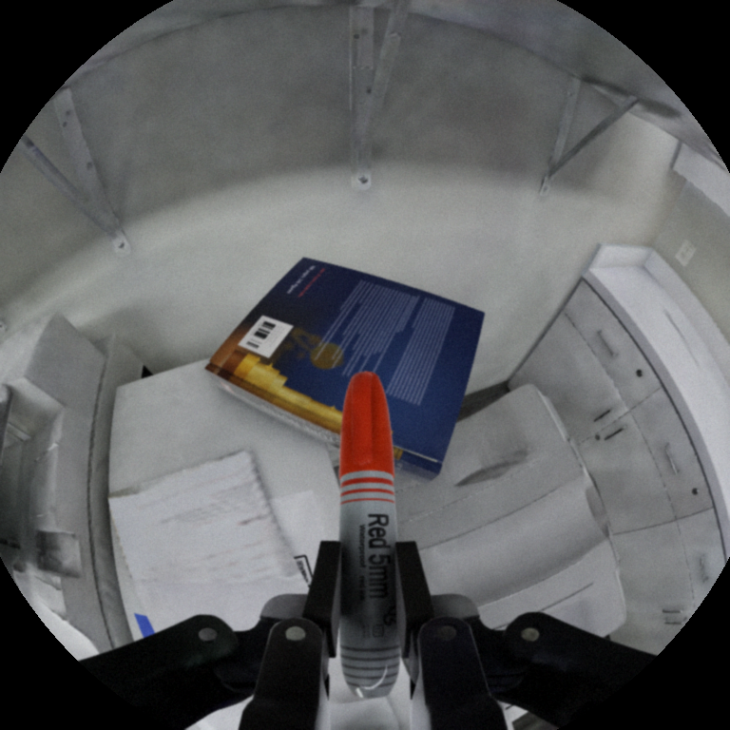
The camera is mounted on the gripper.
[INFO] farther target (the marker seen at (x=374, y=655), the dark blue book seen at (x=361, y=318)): The dark blue book.
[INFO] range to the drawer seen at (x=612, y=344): 0.69 metres.
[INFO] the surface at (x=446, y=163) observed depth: 0.37 metres.
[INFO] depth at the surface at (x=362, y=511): 0.09 metres.
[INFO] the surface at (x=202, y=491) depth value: 0.22 metres.
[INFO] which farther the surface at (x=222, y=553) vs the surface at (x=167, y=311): The surface at (x=167, y=311).
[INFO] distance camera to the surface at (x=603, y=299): 0.69 metres.
